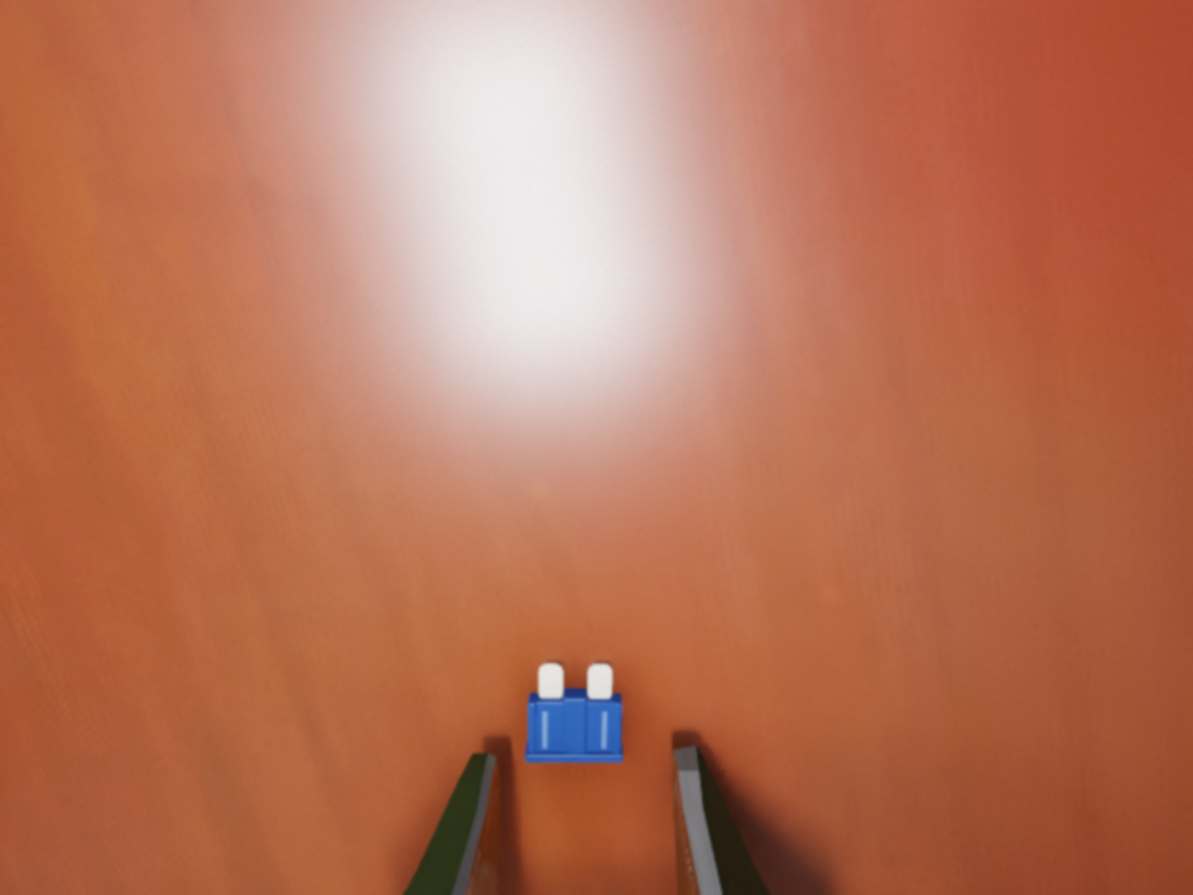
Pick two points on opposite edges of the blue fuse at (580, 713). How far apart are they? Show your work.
Real size: about 1.8 cm
Edges: (528, 713), (622, 713)
Apparent size = 622 - 528 = 94 px
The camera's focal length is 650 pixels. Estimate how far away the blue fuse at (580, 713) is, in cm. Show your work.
Depth = focal length * real size / apparent size = 650 * 1.8 / 94 = 12.4 cm
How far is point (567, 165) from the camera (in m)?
0.11
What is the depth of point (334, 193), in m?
0.11
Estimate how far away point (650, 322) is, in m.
0.12
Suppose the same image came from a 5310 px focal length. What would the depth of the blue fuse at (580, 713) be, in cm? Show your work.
Depth = focal length * real size / apparent size = 5310 * 1.8 / 94 = 101.7 cm
